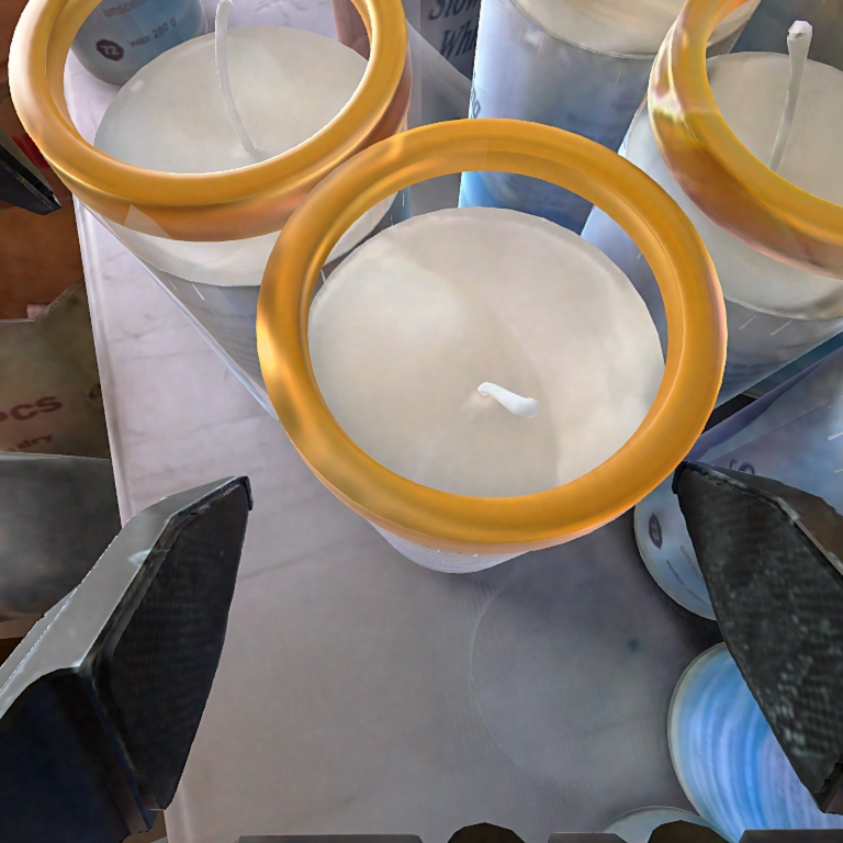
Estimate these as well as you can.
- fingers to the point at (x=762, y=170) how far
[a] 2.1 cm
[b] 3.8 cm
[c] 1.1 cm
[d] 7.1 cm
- d
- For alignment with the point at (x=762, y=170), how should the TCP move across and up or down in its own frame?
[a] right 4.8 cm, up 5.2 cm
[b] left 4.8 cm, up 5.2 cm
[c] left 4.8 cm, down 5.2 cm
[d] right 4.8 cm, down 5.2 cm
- a
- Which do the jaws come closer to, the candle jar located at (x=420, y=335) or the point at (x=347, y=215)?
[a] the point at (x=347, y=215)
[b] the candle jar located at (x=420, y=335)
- b
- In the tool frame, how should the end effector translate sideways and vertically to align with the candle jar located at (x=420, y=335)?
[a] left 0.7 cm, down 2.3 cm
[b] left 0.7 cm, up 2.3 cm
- b
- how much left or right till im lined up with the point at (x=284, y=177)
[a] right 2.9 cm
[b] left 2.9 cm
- b
